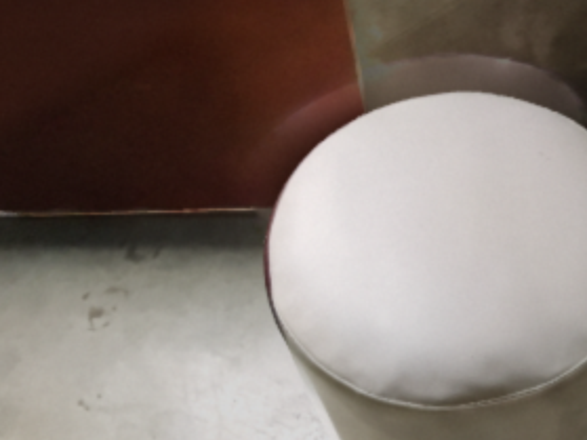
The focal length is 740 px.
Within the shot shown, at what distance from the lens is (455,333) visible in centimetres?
71.2

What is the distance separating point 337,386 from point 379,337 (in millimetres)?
65

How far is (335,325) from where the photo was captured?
2.465ft

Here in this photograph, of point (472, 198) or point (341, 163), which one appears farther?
point (341, 163)

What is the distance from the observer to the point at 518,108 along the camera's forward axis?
877 mm

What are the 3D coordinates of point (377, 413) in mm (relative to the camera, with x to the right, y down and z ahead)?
(84, 195, 729)

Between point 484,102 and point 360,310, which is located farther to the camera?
point 484,102

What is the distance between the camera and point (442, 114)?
891 mm

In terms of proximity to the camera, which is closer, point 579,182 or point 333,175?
point 579,182

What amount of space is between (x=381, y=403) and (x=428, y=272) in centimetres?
14.5

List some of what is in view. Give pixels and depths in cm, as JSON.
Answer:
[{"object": "white round pouffe", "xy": [430, 209], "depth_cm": 80.3}]

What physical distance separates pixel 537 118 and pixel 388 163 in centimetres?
18.6

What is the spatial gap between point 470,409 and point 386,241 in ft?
0.670

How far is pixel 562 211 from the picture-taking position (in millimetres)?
766

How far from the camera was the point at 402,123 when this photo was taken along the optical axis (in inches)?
35.37

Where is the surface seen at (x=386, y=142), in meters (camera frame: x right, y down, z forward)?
(0.111, -0.093, 0.883)

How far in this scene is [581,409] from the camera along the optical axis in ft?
2.521

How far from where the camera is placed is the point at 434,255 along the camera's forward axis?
766 millimetres
